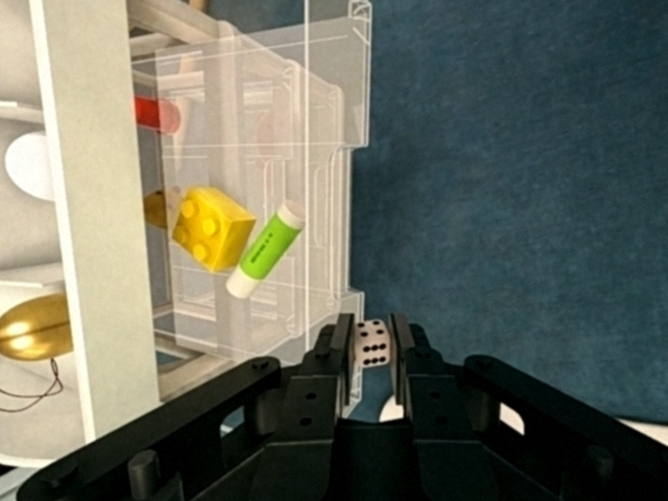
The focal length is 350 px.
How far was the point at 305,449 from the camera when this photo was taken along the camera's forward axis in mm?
63

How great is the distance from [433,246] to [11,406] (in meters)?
0.280

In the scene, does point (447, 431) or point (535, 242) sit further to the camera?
point (535, 242)

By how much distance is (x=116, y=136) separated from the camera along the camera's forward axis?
15.8 centimetres

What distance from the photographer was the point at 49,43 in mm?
135

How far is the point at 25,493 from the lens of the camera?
6.9 centimetres

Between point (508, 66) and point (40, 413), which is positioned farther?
point (508, 66)

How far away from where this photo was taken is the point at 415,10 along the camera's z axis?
273 mm

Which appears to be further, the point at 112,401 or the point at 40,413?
the point at 40,413

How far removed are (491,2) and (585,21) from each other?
2.62 inches

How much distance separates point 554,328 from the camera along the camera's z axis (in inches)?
9.94

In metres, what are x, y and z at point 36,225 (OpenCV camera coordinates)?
(-0.136, -0.012, 0.183)

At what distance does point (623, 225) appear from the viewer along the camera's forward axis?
0.221 meters

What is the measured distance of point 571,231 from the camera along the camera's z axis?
238 mm

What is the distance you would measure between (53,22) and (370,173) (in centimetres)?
22.0

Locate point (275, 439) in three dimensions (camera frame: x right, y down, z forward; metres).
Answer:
(-0.010, 0.037, 0.070)

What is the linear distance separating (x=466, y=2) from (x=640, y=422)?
339mm
